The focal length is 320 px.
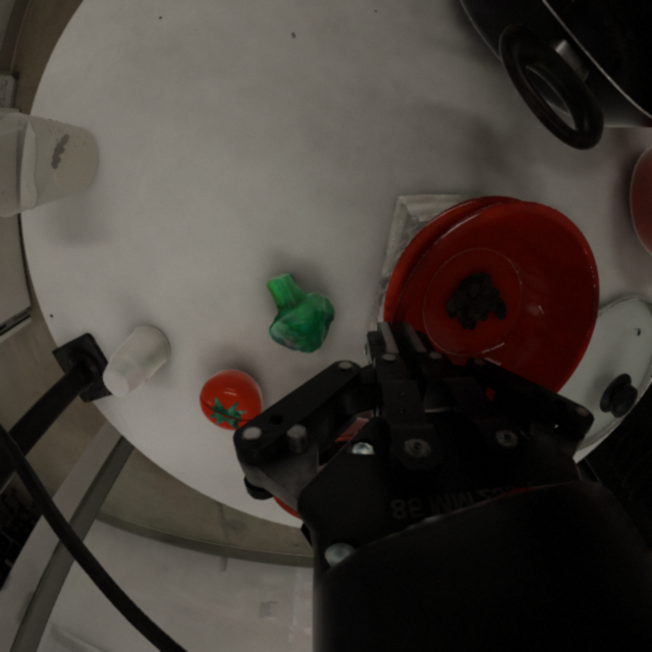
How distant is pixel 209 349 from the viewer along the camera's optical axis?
28.6cm

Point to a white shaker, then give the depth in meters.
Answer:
[154,354], 0.259 meters

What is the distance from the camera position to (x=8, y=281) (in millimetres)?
869

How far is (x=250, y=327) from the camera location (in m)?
0.276

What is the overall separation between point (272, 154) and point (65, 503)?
66.7 cm

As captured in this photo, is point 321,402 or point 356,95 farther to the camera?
point 356,95

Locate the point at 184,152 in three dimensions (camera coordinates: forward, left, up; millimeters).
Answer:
(211, 113, 139)

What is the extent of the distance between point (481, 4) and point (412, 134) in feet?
0.406

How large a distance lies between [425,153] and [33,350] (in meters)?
1.848

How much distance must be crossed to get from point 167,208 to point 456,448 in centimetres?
26.2

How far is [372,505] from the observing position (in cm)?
6.6

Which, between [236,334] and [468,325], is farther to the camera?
[236,334]

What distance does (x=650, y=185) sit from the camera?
0.160 m

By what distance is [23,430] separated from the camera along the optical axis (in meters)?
0.180

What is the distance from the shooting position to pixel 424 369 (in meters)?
0.122

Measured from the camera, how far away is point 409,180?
22.3 cm

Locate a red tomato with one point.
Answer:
(210, 416)

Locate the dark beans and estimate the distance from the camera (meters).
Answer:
(487, 302), 0.212 meters

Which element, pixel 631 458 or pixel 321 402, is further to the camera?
pixel 631 458

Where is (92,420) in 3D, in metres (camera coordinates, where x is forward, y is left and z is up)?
(1.307, 1.230, -0.496)
